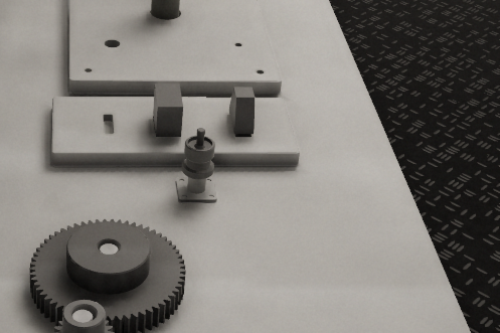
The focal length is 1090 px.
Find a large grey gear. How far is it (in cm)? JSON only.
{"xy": [65, 261], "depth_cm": 43.9}
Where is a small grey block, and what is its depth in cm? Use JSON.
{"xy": [169, 99], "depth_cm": 51.6}
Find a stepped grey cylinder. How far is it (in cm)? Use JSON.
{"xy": [204, 150], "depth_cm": 48.0}
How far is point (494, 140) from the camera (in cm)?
56.0
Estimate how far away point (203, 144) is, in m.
0.485
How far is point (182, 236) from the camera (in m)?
0.472
